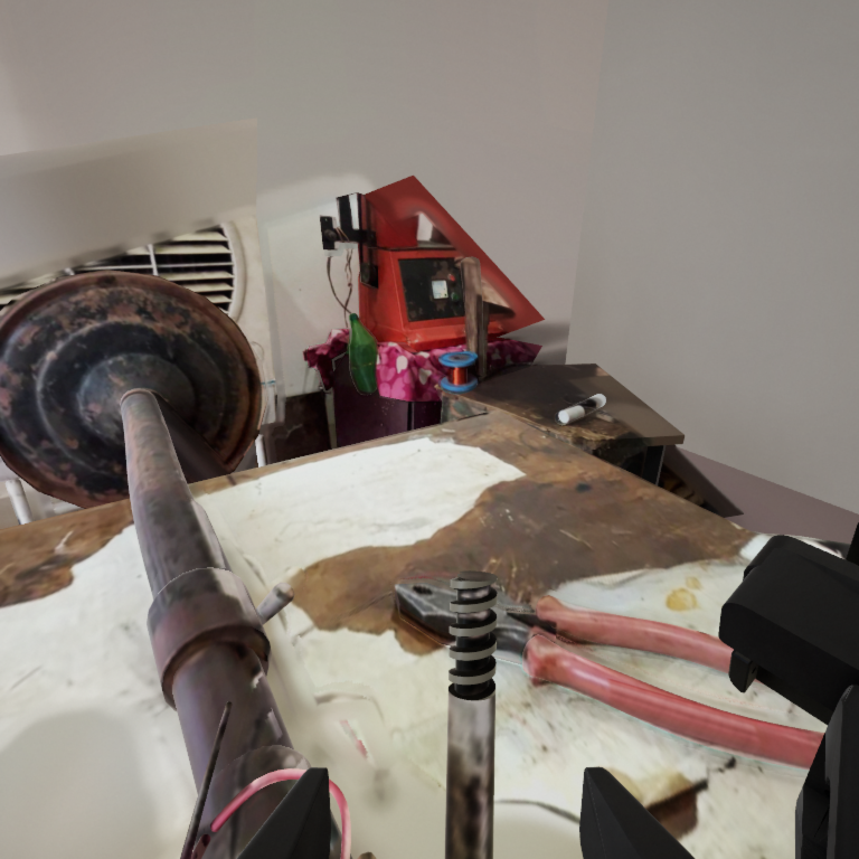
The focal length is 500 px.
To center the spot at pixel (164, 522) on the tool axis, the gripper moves 175mm left and 54mm down.
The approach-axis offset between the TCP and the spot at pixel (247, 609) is 163mm.
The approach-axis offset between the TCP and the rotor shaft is 9mm.
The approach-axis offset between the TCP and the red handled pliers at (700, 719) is 142mm.
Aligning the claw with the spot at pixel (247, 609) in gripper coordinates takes 96mm left and 69mm down.
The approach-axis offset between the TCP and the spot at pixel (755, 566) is 54mm.
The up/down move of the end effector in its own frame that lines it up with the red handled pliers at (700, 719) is 115mm down.
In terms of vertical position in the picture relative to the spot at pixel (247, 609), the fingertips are further down.
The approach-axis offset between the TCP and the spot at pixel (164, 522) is 237mm.
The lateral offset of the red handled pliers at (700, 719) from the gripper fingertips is 127mm right.
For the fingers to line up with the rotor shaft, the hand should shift 3mm right.
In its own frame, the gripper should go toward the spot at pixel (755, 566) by 79mm right and 12mm up.
